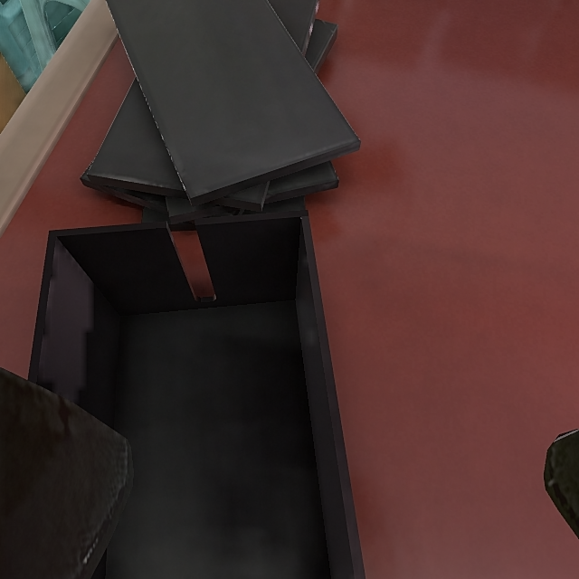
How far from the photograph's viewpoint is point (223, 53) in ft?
0.807

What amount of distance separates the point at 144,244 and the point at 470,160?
204 mm

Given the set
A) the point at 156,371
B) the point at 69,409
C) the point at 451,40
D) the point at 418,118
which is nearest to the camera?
the point at 69,409

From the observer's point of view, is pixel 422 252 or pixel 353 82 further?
pixel 353 82

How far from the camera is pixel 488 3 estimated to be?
34.5 cm

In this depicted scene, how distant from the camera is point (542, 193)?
0.266 meters

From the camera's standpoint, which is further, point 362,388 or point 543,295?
point 543,295

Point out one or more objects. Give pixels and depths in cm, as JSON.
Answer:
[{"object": "flat black slab", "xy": [272, 119], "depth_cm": 22.7}]

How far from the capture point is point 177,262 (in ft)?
0.607

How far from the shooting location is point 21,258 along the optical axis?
0.240 metres

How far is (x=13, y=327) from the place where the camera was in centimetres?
22.3

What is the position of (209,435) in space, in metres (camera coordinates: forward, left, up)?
(0.200, 0.035, -0.064)

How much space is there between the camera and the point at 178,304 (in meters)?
0.220

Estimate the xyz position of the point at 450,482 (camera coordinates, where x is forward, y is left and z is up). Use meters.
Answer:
(0.196, -0.069, -0.083)

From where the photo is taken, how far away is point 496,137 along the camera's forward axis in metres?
0.284

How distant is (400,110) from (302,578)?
0.263 metres

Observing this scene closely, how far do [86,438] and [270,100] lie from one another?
0.199 m

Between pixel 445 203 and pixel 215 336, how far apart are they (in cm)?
15.0
